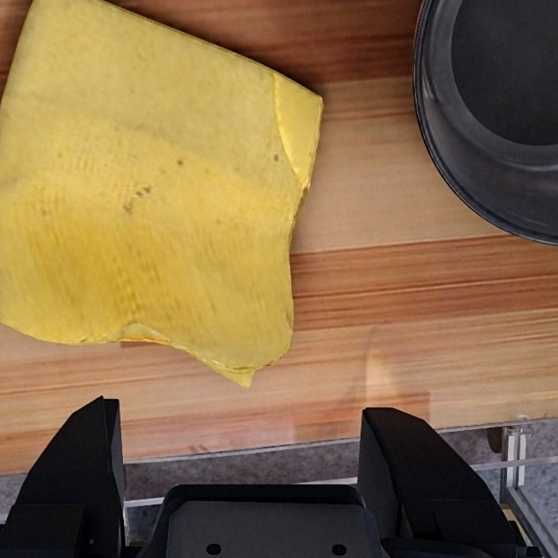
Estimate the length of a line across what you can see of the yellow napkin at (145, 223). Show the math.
Actual span: about 10.3 cm
Opposite edges: (117, 342), (190, 35)
Span in pixels = sqrt((190 - 117)^2 + (342 - 35)^2) = 316 px
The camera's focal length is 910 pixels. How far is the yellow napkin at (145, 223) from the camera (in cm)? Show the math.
Distance = focal length * actual span / span in pixels = 910 * 10.3 / 316 = 29.7 cm
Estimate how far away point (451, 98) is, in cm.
31.3
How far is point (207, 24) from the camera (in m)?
0.300
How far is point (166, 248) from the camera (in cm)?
31.2
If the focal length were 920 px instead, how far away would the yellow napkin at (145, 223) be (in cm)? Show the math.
Distance = focal length * actual span / span in pixels = 920 * 10.3 / 316 = 30.0 cm
